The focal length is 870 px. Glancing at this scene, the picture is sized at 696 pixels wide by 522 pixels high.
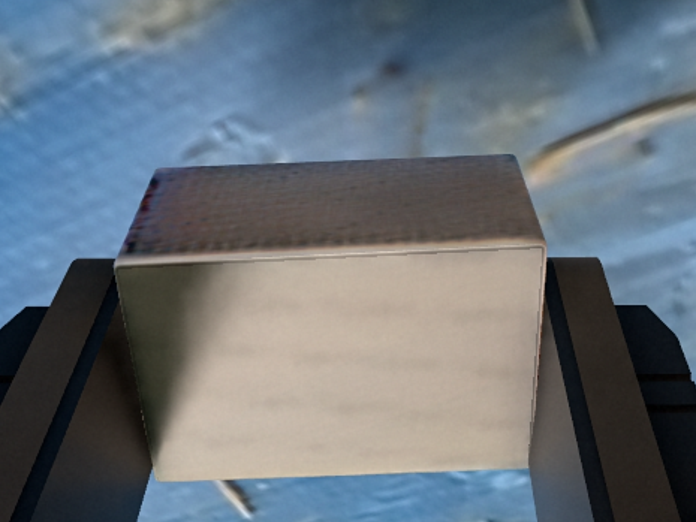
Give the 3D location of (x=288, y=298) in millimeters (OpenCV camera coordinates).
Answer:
(-6, 4, 84)

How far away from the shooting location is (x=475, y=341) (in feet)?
0.283

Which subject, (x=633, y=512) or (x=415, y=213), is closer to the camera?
(x=633, y=512)

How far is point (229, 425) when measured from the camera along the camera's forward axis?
0.094 meters

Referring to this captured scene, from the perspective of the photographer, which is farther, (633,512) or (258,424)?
(258,424)

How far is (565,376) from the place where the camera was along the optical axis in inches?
3.02

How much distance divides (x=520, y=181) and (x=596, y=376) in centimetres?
2.3

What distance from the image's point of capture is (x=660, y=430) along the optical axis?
7.6cm

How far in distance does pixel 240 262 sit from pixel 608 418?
3.6cm

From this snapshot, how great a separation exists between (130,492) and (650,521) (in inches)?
2.08

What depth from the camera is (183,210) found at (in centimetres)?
9.0

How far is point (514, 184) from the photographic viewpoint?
89 mm

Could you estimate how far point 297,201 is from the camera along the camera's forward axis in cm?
9.0

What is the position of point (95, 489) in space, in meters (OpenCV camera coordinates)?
(-0.023, 0.021, 0.081)

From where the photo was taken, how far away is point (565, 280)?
88 mm
